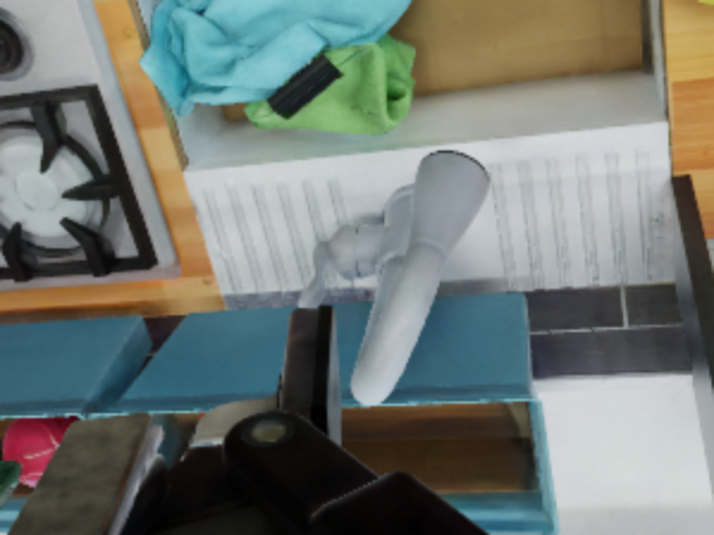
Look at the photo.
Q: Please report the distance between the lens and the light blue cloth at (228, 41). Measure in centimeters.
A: 63.3 cm
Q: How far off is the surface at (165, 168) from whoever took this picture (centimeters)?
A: 64.9 cm
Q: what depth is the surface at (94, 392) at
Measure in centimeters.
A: 58.2 cm
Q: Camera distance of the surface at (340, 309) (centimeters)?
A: 61.2 cm
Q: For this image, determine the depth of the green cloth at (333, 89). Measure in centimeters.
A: 61.1 cm
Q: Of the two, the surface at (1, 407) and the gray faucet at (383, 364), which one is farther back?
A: the surface at (1, 407)
